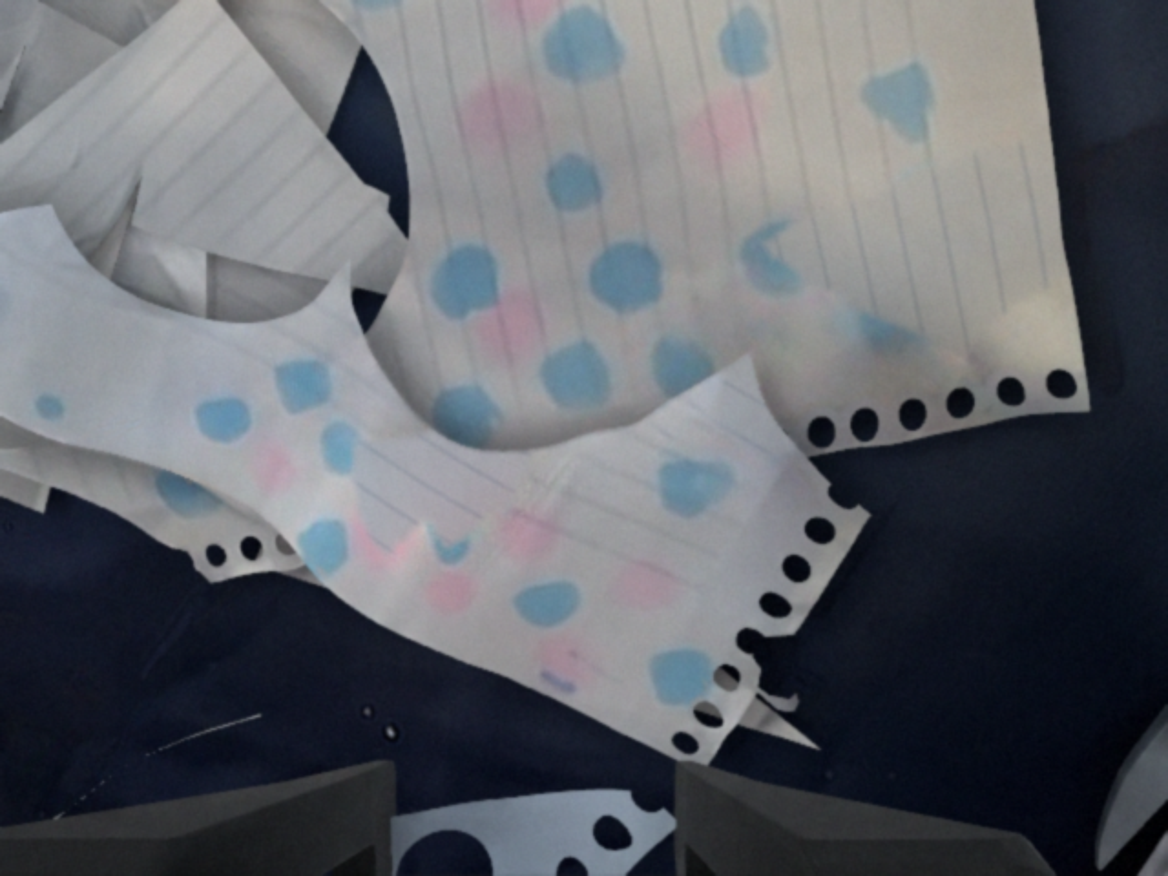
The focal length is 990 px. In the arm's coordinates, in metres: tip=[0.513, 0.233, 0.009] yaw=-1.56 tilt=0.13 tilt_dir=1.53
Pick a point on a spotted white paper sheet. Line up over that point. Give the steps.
Spotted white paper sheet: at (736, 168)
Spot straight below the gripper: (577, 687)
Offset right in the image: about 0.029 m
Offset up in the image: about 0.100 m
Image right, in the arm's axes = (cos(yaw), sin(yaw)) = (cos(-1.56), sin(-1.56)) = (0.011, -1.000)
Image up, in the arm's axes = (-sin(yaw), cos(yaw)) = (1.000, 0.011)
Move = offset right * image right + offset up * image up = 0.029 * (0.011, -1.000) + 0.100 * (1.000, 0.011) = (0.100, -0.028) m
New position = tip + move = (0.513, 0.233) + (0.100, -0.028) = (0.613, 0.205) m
Distance to move = sqrt(0.100^2 + (-0.028)^2) = 0.104 m
Lined up already (within 0.02 m)? 0.104 >= 0.02, so no
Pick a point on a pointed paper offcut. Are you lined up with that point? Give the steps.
Pointed paper offcut: at (763, 719)
Spot straight below the gripper: (577, 687)
Offset right in the image: about 0.037 m
Offset up in the image: about -0.007 m
Image right, in the arm's axes = (cos(yaw), sin(yaw)) = (cos(-1.56), sin(-1.56)) = (0.011, -1.000)
Image up, in the arm's axes = (-sin(yaw), cos(yaw)) = (1.000, 0.011)
Move = offset right * image right + offset up * image up = 0.037 * (0.011, -1.000) + (-0.007) * (1.000, 0.011) = (-0.007, -0.037) m
New position = tip + move = (0.513, 0.233) + (-0.007, -0.037) = (0.506, 0.196) m
Distance to move = sqrt((-0.007)^2 + (-0.037)^2) = 0.038 m
Lined up (within 0.02 m)? 0.038 >= 0.02, so no
